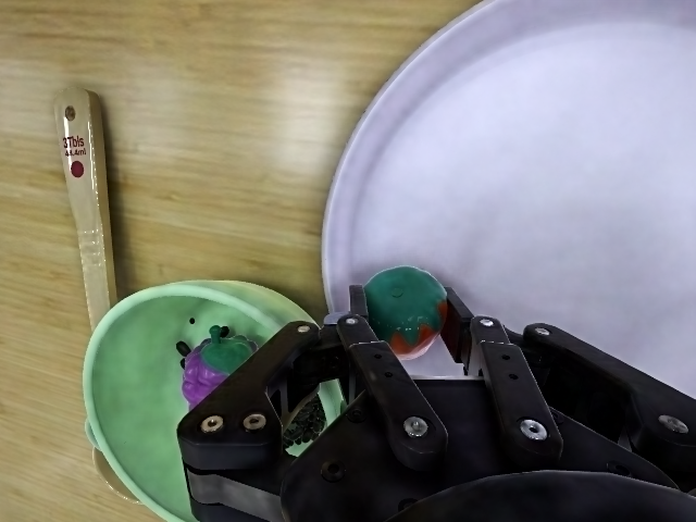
Of the wooden spoon at (95, 219) and the point at (659, 148), the more remote from the camera is the wooden spoon at (95, 219).
The point at (207, 44) lies at roughly 189 millimetres from the camera.
Seen from the camera, of the point at (34, 39) and the point at (559, 204) the further one is the point at (34, 39).
In camera coordinates, the point at (485, 64) has a depth of 158 millimetres.
Looking through the camera, the point at (554, 129) is about 157 millimetres away.
Going straight from the point at (34, 39) to the wooden spoon at (95, 219) covers 125 millimetres.
In camera coordinates, the point at (380, 251) has a depth of 188 millimetres.
